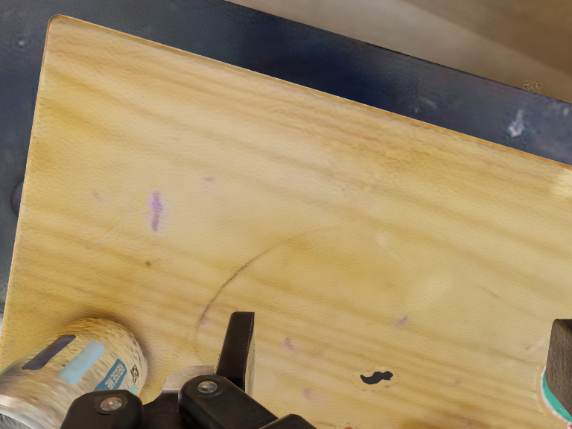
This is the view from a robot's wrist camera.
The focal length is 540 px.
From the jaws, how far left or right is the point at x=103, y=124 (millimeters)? left by 148 millimeters
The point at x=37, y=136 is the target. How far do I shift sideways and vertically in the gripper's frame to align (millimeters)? left by 191 millimeters and up by 39 millimeters
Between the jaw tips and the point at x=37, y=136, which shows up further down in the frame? the jaw tips
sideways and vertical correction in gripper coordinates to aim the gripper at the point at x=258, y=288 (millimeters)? left by 53 millimeters and down by 57 millimeters
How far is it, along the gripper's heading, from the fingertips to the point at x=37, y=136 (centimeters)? around 17.8 centimeters
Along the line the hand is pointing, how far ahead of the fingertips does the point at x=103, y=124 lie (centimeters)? around 17.5 centimeters
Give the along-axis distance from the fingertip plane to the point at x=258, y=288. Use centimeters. around 16.7 centimeters
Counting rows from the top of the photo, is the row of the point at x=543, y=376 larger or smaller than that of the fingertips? larger
